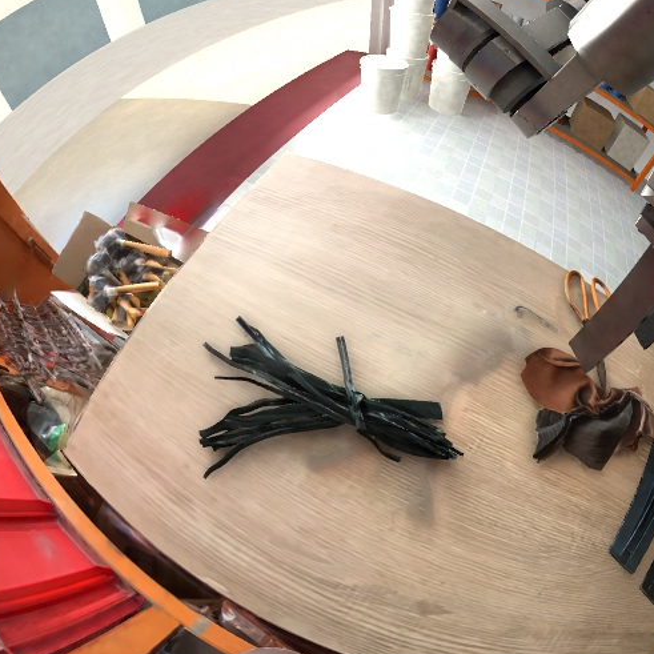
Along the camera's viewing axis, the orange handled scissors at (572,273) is 39.6 cm out.
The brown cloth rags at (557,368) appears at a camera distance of 33.9 cm.
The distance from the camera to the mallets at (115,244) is 82.1 cm.
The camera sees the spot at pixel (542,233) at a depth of 139.6 cm.
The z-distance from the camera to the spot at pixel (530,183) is 156.7 cm.
